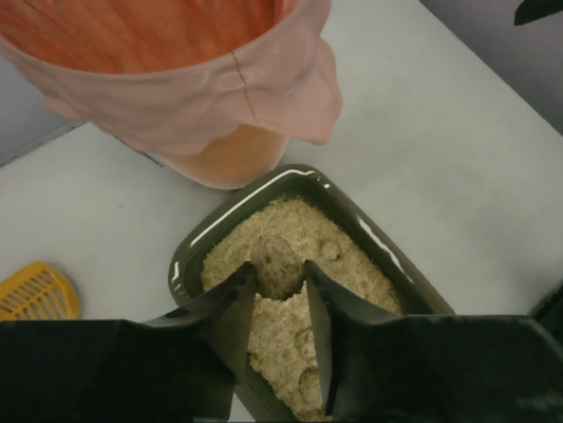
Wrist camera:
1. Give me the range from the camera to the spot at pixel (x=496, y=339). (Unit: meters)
Approximately 0.030 meters.
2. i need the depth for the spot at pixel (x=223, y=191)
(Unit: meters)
Roughly 0.361 meters.
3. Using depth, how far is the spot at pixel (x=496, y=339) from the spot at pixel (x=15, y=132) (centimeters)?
Somewhere around 61.8 centimeters.
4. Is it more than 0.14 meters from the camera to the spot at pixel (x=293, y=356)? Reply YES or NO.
YES
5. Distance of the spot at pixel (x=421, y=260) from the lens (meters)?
Estimated at 0.343 meters.
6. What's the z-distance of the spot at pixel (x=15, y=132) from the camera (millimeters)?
Close to 367 millimeters.
